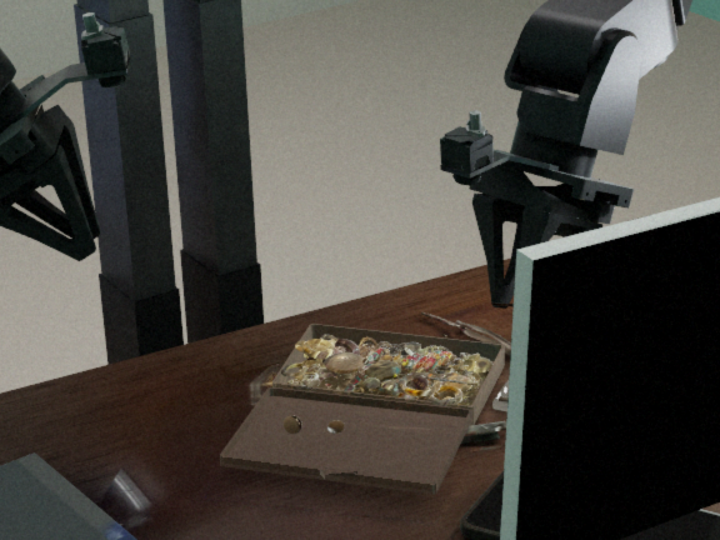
Question: Estimate the real-world distance between the beige oval disc at pixel <346, 366> and the large steel tweezers at pixel <485, 339>.
Answer: 0.13 m

Question: Does the large steel tweezers at pixel <485, 339> lie beyond 3 m of the camera?
Answer: no

Question: From the camera, how far is point <664, 291>?
Answer: 0.80 m

Question: How far is the multicoloured bead bracelet at pixel <441, 359> from where the picture was taken?
Answer: 1.23 m

Question: I want to know how far point <254, 474> is from the multicoloured bead bracelet at pixel <441, 359>.
Answer: 0.16 m

